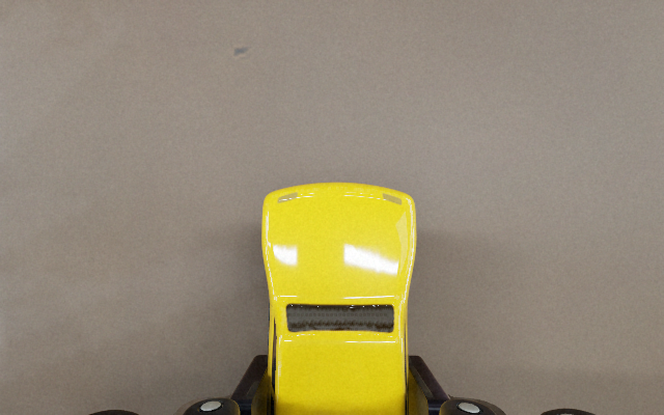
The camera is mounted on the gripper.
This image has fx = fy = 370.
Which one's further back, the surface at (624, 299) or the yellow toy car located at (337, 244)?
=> the surface at (624, 299)
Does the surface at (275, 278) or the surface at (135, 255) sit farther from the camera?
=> the surface at (135, 255)
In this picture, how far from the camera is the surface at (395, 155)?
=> about 18.0 centimeters
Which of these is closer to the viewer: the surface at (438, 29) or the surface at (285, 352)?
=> the surface at (285, 352)
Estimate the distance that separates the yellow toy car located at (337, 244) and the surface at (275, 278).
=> about 2.0 centimeters
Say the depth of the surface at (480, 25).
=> about 18.6 centimeters
